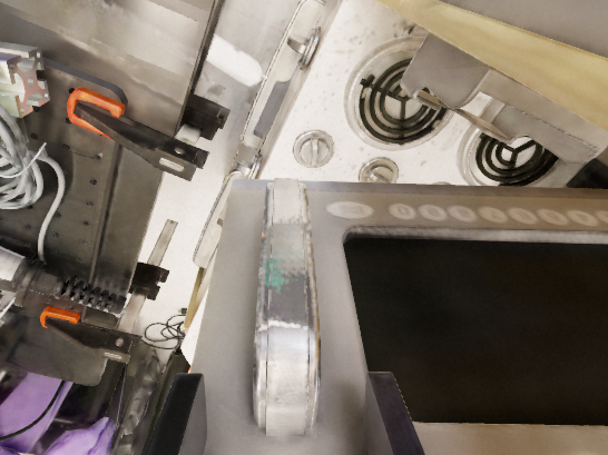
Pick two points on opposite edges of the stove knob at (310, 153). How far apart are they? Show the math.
True size ≈ 3.7 cm
Opposite edges: (303, 161), (323, 140)
Size in pixels = √((323 - 303)² + (161 - 140)²) = 29 px
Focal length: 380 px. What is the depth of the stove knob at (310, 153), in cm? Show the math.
Depth = focal length × true size / size in pixels = 380 × 3.7 / 29 = 48.5 cm
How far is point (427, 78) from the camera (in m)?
0.188
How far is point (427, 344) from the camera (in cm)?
14.7
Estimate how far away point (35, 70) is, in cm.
26.4
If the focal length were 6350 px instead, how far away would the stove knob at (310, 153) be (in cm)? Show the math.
Depth = focal length × true size / size in pixels = 6350 × 3.7 / 29 = 810.2 cm
